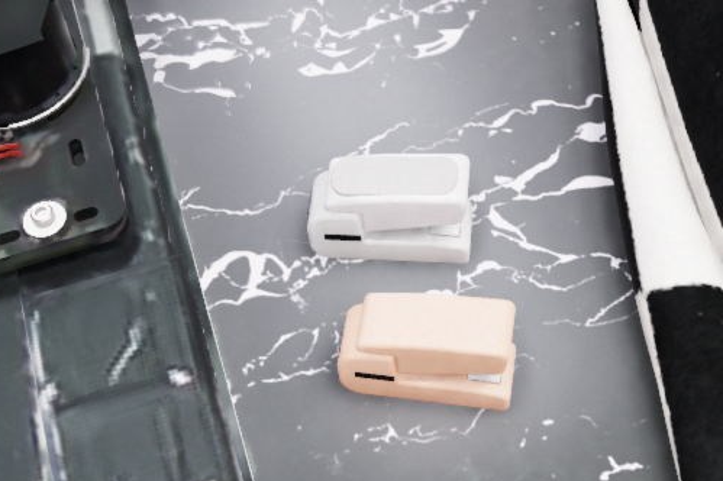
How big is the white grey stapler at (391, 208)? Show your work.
True size ≈ 6.9 cm
Endpoints: (307, 208), (472, 208)
Size in the image = 472 − 307 = 165 px
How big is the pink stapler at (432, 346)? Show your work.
True size ≈ 6.8 cm
Endpoints: (340, 335), (515, 356)
Size in the image = √((515 − 340)² + (356 − 335)²) = 176 px
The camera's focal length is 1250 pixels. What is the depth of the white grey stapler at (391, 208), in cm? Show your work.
Distance = focal length × true size / size in the image = 1250 × 6.9 / 165 = 52.3 cm
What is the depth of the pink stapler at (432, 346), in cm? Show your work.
Distance = focal length × true size / size in the image = 1250 × 6.8 / 176 = 48.3 cm
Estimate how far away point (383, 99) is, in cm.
57.0
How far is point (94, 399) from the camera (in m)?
0.515
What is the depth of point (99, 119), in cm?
56.6
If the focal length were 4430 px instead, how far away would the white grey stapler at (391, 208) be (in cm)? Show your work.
Distance = focal length × true size / size in the image = 4430 × 6.9 / 165 = 185.3 cm
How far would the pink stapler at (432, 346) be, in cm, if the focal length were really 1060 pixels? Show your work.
Distance = focal length × true size / size in the image = 1060 × 6.8 / 176 = 41.0 cm
